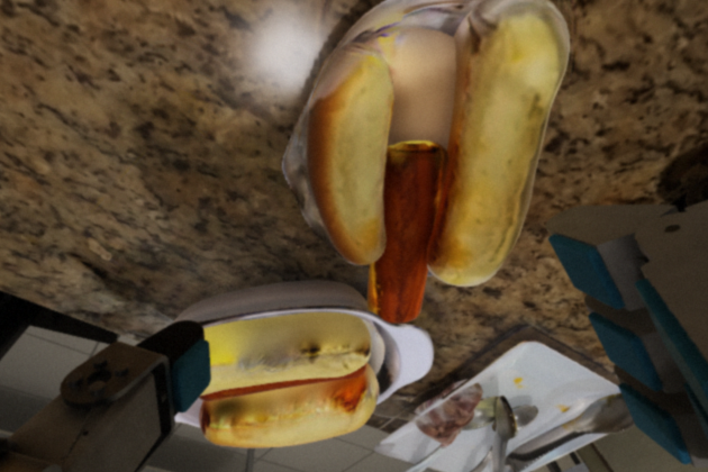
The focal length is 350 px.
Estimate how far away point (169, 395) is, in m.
0.118
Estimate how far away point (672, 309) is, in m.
0.068
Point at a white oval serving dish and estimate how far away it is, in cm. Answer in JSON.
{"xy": [411, 360], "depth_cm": 26.2}
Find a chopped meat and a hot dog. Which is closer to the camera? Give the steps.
Chopped meat: pixel (460, 409), depth ≈ 34.4 cm
Hot dog: pixel (413, 83), depth ≈ 16.3 cm
Compare the depths: 16.3 < 34.4
Closer to the camera: hot dog
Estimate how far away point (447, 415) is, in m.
0.352
